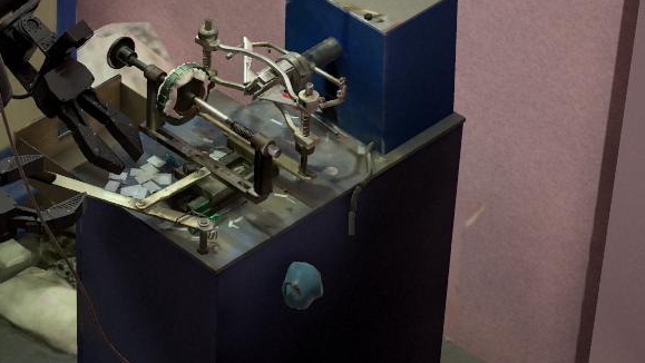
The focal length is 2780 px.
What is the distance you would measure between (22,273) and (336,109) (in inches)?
42.24

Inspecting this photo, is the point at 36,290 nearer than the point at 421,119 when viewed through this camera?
No

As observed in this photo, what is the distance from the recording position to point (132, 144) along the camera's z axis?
423.1 cm

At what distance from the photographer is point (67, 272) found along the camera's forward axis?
205.75 inches

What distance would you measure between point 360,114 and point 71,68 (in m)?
0.453

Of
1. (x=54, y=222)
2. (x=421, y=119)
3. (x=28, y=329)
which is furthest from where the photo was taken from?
(x=28, y=329)

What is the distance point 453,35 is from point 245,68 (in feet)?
1.129

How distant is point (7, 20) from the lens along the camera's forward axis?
4.238 meters

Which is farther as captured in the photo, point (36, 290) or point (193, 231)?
point (36, 290)

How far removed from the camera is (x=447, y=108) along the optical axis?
439.2cm

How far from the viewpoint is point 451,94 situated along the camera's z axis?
4384mm

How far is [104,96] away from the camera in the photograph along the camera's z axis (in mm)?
4511

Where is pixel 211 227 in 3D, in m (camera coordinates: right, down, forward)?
(-0.164, 0.068, 4.079)

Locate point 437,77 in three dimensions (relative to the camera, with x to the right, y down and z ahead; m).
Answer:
(0.179, -0.162, 4.334)

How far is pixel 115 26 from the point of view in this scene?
533.3 centimetres

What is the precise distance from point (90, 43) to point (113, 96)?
0.823 meters

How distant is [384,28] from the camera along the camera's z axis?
13.750 feet

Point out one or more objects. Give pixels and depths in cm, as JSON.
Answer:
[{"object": "green segmented ring", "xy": [183, 82], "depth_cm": 413.7}, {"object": "light blue bag", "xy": [301, 274], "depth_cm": 418.1}, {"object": "metal spindle", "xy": [120, 49], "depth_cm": 423.7}, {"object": "pale stuffed bag", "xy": [30, 293], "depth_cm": 516.3}, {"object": "small pale box", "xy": [6, 264], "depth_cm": 525.4}]
